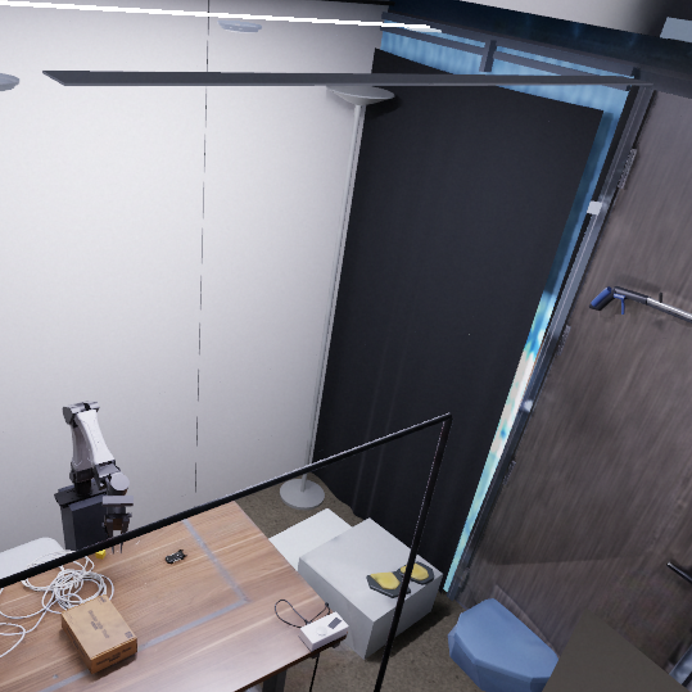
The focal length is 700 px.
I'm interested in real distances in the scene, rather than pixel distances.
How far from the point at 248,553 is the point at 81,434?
0.696 m

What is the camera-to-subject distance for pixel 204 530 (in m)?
2.400

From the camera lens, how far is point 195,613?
2065 millimetres

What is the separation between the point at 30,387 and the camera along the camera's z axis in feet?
9.212

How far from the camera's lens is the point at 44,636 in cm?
189.9

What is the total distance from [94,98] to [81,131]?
11.8cm

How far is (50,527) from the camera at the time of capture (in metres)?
3.156

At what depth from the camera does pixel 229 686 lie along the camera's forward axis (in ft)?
6.070

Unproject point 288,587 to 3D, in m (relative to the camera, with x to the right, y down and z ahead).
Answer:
(-0.192, 0.801, 2.222)

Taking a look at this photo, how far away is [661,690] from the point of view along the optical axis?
97.5cm

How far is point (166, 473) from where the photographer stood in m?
3.474

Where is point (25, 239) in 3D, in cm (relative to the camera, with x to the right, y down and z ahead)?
(-116.8, -37.3, 257.0)
